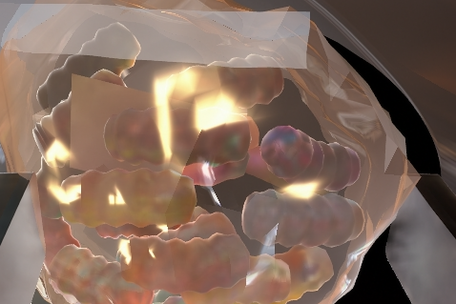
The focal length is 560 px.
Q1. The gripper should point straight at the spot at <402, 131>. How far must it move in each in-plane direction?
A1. right by 50 mm and up by 5 mm

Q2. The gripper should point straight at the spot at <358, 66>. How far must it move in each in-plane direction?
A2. right by 38 mm and up by 21 mm

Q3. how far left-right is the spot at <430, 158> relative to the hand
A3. right by 58 mm

